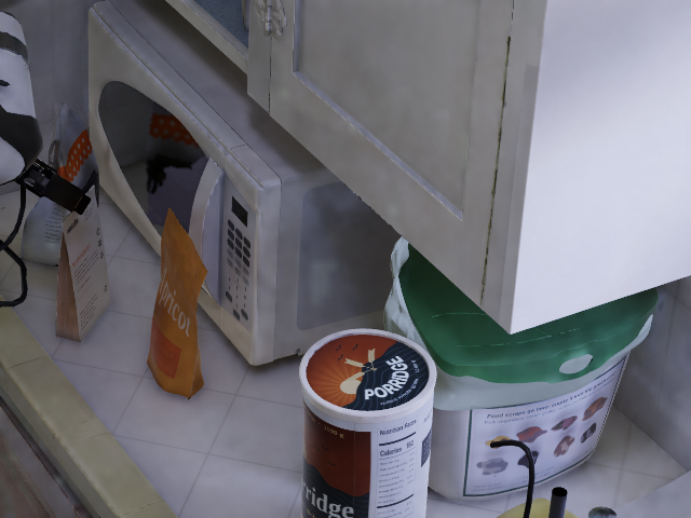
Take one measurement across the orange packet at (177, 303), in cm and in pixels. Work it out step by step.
Actual span ≈ 19.0 cm
Endpoints: (174, 393), (181, 225)
Span in pixels = √((181 − 174)² + (393 − 225)²) = 168 px
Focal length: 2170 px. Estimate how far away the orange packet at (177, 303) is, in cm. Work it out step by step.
Depth = focal length × actual span / span in pixels = 2170 × 19.0 / 168 = 245.4 cm
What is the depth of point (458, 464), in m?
2.23
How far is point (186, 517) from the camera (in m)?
2.23
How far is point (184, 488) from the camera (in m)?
2.27
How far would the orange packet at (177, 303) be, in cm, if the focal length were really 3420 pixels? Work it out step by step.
Depth = focal length × actual span / span in pixels = 3420 × 19.0 / 168 = 386.8 cm
